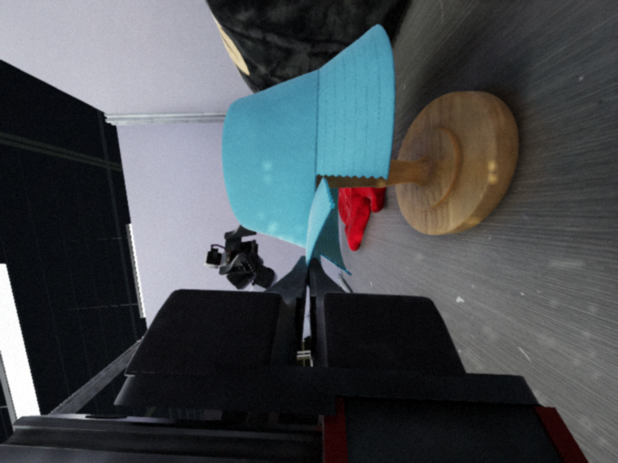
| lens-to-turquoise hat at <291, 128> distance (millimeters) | 134 |
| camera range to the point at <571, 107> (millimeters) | 121 |
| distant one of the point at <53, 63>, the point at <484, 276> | point at <53, 63> |
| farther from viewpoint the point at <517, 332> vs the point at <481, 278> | point at <481, 278> |
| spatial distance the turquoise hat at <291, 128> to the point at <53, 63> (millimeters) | 853 |
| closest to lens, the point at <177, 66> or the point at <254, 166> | point at <254, 166> |
